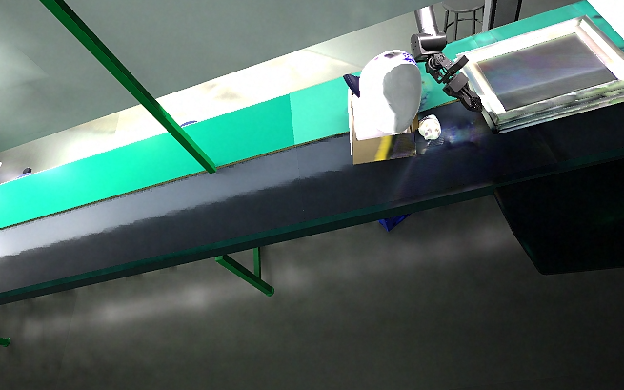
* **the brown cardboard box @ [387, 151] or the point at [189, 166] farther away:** the point at [189, 166]
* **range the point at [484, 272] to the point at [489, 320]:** 23 cm
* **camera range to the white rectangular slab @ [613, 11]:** 156 cm
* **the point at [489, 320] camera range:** 182 cm
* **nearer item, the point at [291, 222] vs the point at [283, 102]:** the point at [291, 222]
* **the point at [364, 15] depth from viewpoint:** 122 cm
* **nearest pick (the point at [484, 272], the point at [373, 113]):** the point at [373, 113]
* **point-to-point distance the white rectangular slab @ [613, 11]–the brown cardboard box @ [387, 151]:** 114 cm
